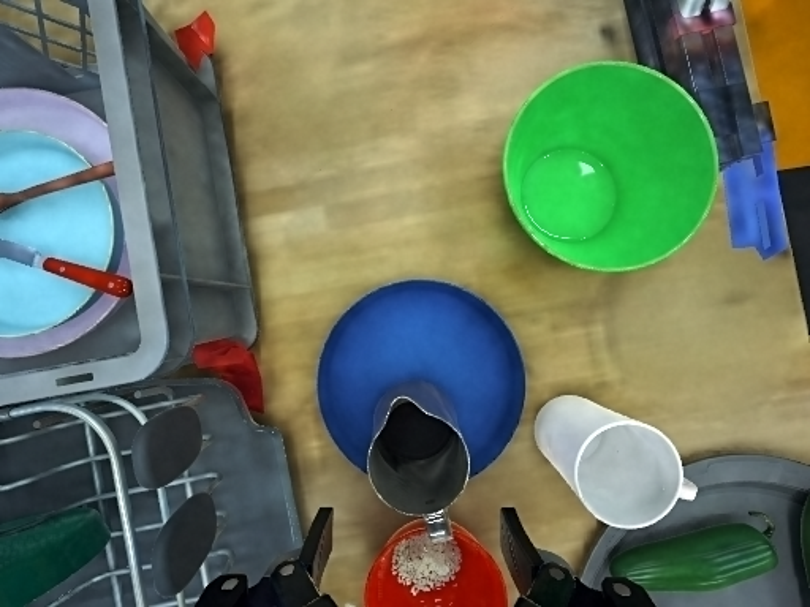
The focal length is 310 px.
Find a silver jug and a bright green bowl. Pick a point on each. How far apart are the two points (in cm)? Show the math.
Silver jug: at (427, 437), depth ~ 29.2 cm
Bright green bowl: at (617, 199), depth ~ 29.2 cm
Difference across the image ~ 28.2 cm
Depth difference = 29.2 - 29.2 = 0.0 cm
Straight-line distance = sqrt(difference across the image**2 + depth difference**2) = sqrt(28.2**2 + 0.0**2) = 28.2 cm
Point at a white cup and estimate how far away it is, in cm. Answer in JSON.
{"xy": [630, 471], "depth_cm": 24.8}
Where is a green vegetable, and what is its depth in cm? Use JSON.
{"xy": [731, 542], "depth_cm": 26.1}
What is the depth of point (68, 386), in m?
0.182
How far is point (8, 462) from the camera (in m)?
0.270
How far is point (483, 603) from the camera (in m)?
0.262
